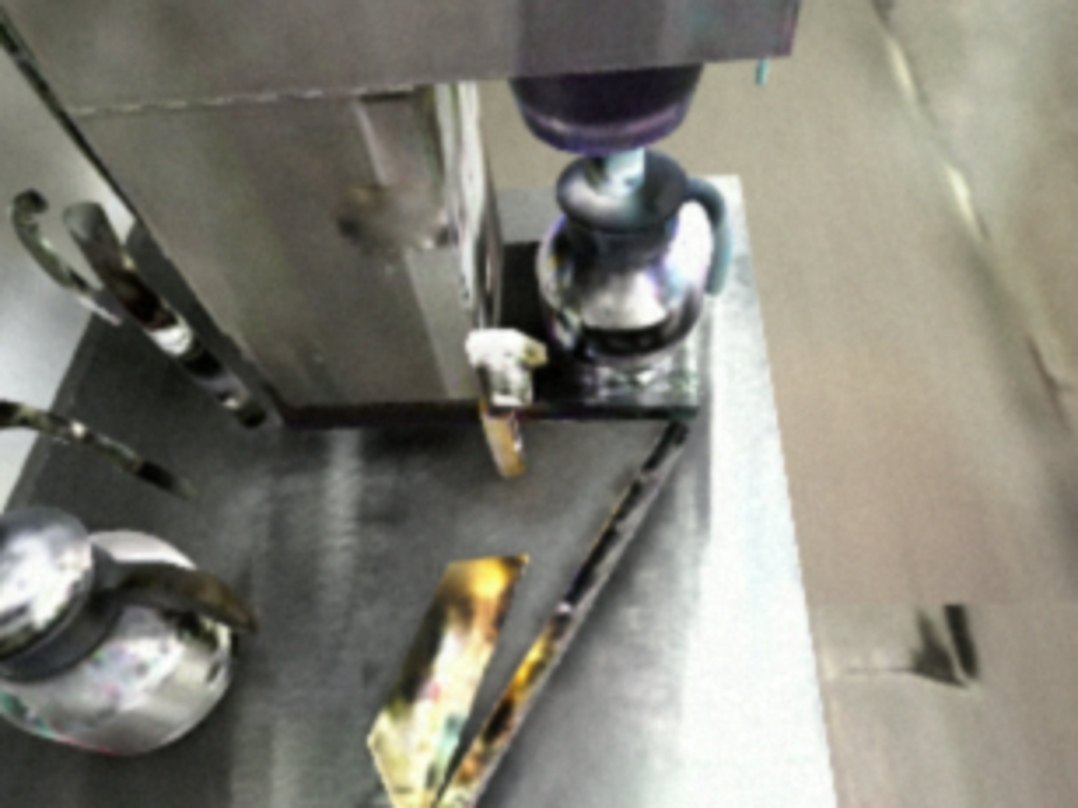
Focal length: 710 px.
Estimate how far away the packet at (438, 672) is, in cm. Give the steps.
Real size ≈ 20.0 cm
Edges: (391, 796), (482, 560)
Size in pixels = √((482 − 391)² + (796 − 560)²) = 253 px
Distance = focal length × real size ÷ size in pixels = 710 × 20.0 ÷ 253 = 56.1 cm
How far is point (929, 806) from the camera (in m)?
1.316
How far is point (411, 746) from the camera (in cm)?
55.2
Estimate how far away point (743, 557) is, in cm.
62.3
